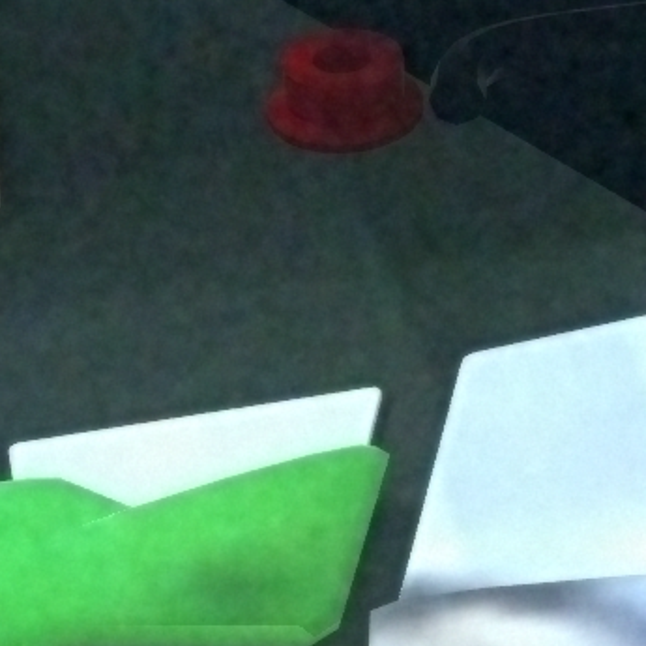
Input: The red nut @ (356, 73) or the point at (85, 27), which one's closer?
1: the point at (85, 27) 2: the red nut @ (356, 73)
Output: 2
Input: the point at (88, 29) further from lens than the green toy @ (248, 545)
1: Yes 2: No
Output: 1
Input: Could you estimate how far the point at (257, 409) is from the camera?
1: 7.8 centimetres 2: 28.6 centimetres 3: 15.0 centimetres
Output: 2
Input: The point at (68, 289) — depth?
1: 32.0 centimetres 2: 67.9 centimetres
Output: 1
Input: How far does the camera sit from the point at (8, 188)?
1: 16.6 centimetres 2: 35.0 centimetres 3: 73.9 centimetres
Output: 2
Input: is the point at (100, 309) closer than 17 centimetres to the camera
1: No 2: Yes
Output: 1
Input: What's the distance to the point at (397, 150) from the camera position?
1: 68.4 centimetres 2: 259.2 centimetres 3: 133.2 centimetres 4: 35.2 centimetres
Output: 4
